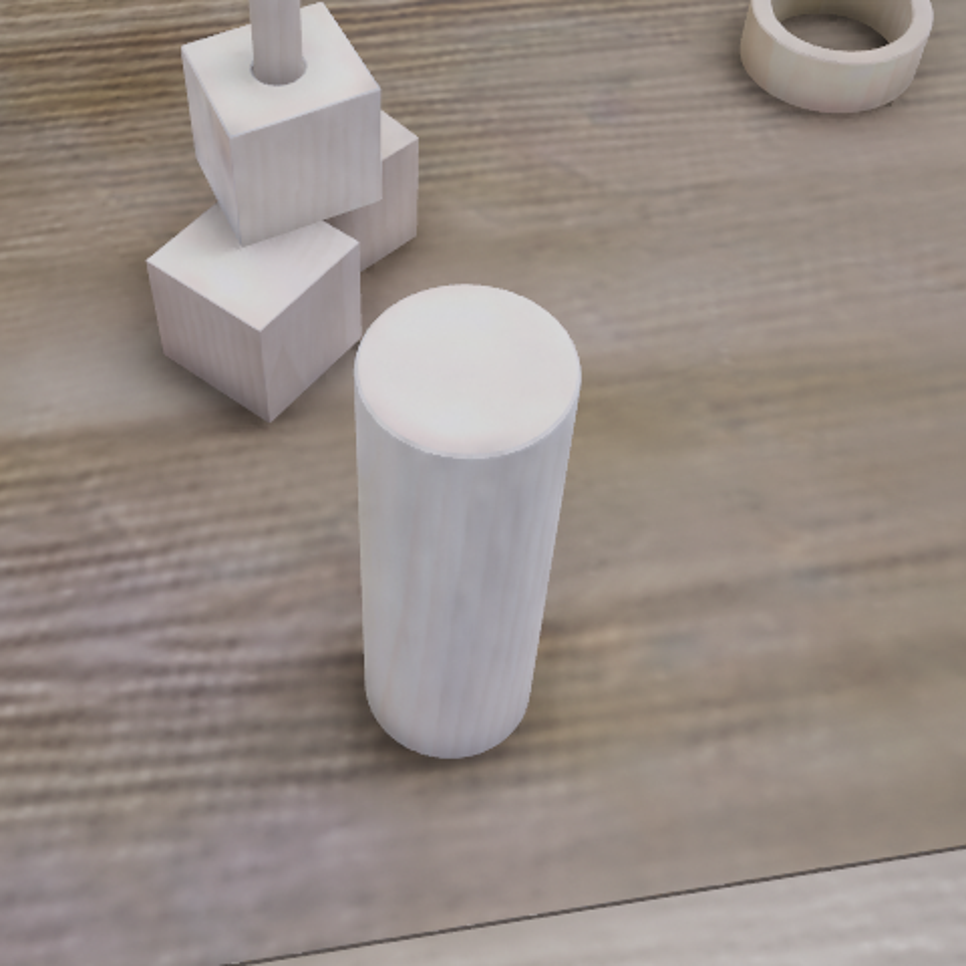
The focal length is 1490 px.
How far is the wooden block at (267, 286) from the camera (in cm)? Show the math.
Real size: about 4.3 cm
Edges: (183, 366), (331, 226)
Size in the image = sqrt((331 - 183)^2 + (366 - 226)^2) = 204 px
Distance from the camera = focal length * real size / size in the image = 1490 * 4.3 / 204 = 31.4 cm
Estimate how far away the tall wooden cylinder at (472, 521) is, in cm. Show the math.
Real size: about 2.9 cm
Edges: (358, 521), (558, 521)
Size in the image = 558 - 358 = 200 px
Distance from the camera = focal length * real size / size in the image = 1490 * 2.9 / 200 = 21.6 cm
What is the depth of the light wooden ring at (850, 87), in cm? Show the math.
Real size: about 4.0 cm
Edges: (740, 56), (921, 56)
Size in the image = 921 - 740 = 181 px
Distance from the camera = focal length * real size / size in the image = 1490 * 4.0 / 181 = 32.9 cm
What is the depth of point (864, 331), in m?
0.310
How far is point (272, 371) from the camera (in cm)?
29.2
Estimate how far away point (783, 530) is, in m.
0.283
